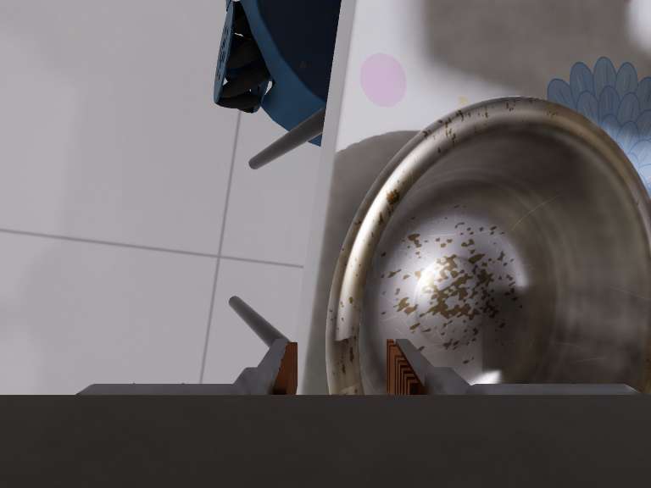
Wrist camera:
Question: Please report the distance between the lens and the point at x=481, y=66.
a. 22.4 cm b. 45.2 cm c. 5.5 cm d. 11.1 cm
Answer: a

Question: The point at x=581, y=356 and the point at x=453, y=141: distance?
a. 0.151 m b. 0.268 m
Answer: a

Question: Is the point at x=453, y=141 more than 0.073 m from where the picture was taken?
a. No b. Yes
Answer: b

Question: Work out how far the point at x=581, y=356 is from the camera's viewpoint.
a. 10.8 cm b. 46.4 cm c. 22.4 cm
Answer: c

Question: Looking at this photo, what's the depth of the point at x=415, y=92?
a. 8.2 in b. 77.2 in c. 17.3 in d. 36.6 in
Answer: a

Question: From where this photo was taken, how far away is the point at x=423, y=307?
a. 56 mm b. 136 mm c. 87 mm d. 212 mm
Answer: d

